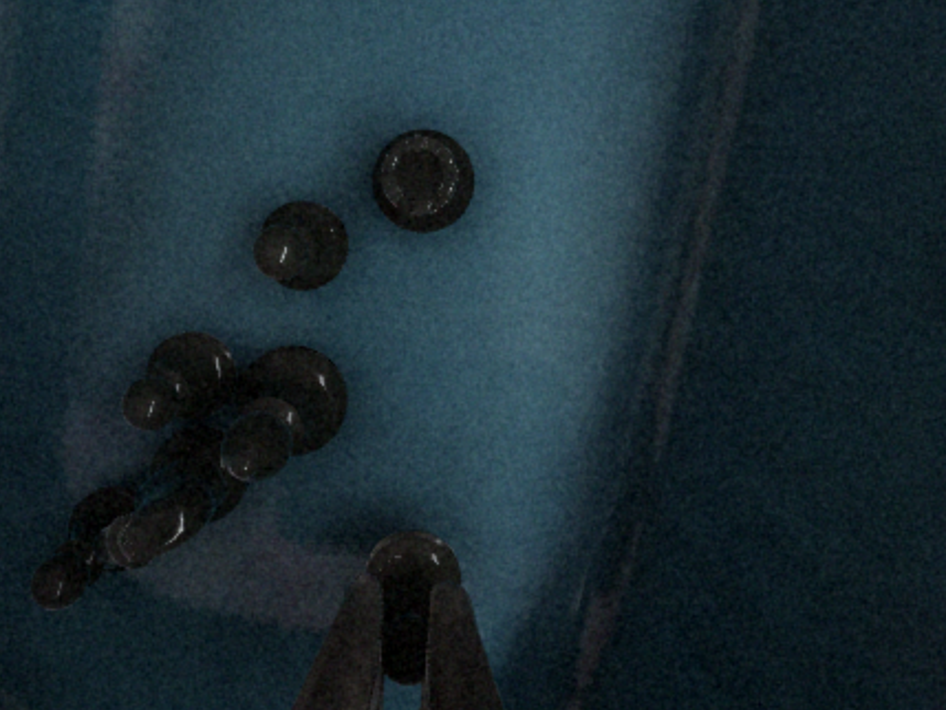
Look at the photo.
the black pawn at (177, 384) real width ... 1.5 cm
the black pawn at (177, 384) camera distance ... 10.9 cm
